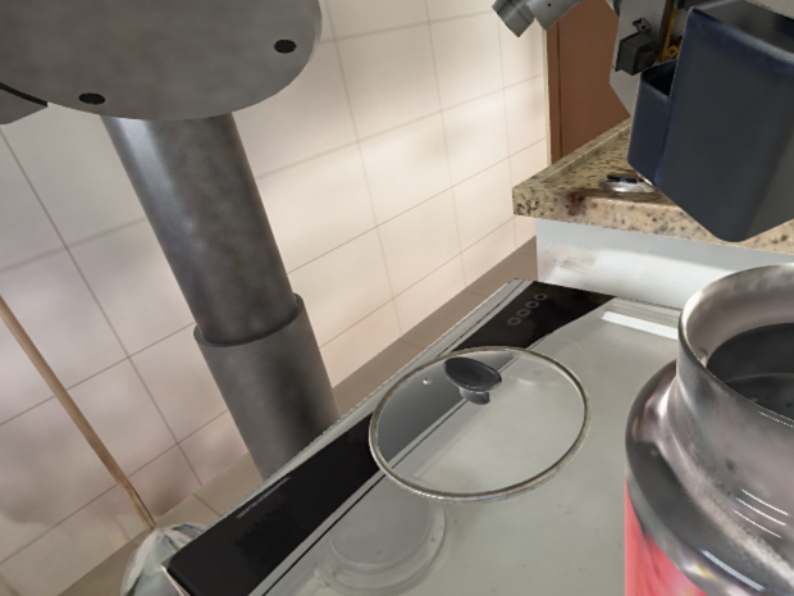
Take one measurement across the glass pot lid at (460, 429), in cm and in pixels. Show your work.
Physical size ≈ 19.8 cm
Edges: (371, 452), (589, 398)
Size in the image = √((589 − 371)² + (452 − 398)²) = 225 px
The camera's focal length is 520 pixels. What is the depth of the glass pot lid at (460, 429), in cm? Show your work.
Depth = focal length × physical size / size in the image = 520 × 19.8 / 225 = 45.8 cm
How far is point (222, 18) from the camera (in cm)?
8.0
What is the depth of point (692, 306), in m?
0.12
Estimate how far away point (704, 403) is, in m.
0.10
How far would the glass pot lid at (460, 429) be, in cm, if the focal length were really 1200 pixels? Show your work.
Depth = focal length × physical size / size in the image = 1200 × 19.8 / 225 = 105.6 cm
